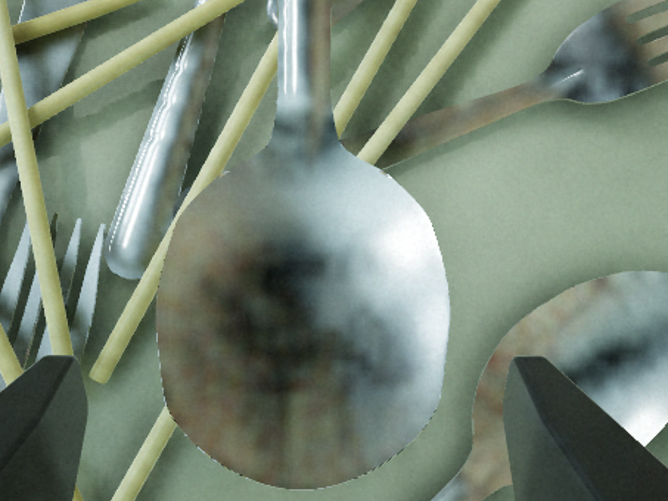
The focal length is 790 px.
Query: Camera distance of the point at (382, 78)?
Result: Approximately 22.2 cm.
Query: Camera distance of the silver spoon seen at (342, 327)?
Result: Approximately 11.9 cm.
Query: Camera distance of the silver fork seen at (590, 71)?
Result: Approximately 21.5 cm.
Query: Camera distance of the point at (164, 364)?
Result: Approximately 11.0 cm.
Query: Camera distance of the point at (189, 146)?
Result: Approximately 21.2 cm.
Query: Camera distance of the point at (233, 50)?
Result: Approximately 22.4 cm.
